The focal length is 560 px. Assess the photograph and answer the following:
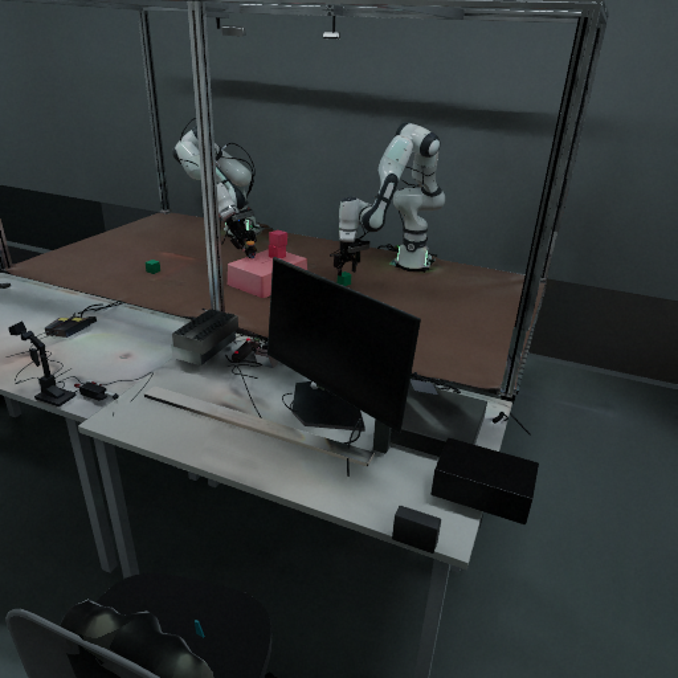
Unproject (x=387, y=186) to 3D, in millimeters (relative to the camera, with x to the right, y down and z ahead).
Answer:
(207, -656, 2415)

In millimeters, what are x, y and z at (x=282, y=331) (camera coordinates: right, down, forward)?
(-175, -23, 1746)

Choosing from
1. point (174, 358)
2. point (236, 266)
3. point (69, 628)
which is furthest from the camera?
point (236, 266)

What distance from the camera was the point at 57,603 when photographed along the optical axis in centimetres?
198.2

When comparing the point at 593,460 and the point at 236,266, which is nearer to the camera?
the point at 236,266

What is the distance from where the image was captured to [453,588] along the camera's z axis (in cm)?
209.2

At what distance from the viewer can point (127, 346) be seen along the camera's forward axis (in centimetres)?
212.3

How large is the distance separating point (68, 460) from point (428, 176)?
2138mm

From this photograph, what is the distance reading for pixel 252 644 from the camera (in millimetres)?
1373

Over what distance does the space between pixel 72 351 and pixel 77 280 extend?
67.7cm

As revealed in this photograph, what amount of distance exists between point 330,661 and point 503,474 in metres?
0.923

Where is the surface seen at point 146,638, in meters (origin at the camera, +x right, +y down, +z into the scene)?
(-0.330, 0.514, 0.964)

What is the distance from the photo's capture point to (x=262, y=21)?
3387 mm

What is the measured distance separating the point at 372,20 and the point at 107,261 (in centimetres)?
196.5

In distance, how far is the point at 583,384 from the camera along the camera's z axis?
337.5 cm

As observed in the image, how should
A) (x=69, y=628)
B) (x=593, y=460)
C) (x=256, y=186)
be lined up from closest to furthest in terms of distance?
(x=69, y=628) → (x=593, y=460) → (x=256, y=186)

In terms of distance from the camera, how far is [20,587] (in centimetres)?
203.2

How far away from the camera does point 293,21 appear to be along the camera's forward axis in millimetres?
3318

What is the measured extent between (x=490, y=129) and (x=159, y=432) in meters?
2.490

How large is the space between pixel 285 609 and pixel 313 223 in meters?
2.544

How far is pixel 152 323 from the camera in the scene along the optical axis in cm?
229.0

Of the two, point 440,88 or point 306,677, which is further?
point 440,88
